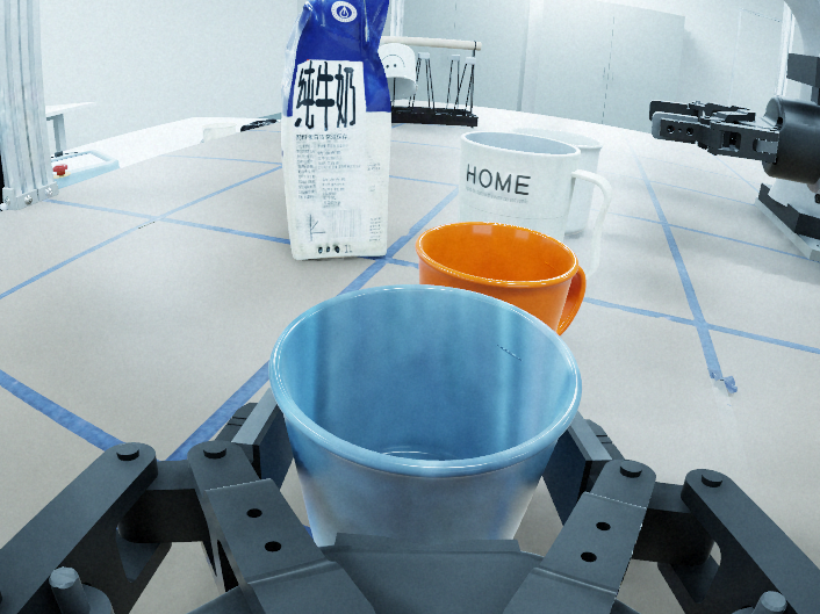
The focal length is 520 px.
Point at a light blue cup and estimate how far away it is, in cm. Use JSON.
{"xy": [386, 436], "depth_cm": 17.7}
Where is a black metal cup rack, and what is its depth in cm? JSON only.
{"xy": [439, 117], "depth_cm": 101.8}
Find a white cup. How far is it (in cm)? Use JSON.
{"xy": [509, 167], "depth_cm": 30.6}
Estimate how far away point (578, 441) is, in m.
0.116
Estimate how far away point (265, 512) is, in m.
0.075
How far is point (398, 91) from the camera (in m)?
1.036
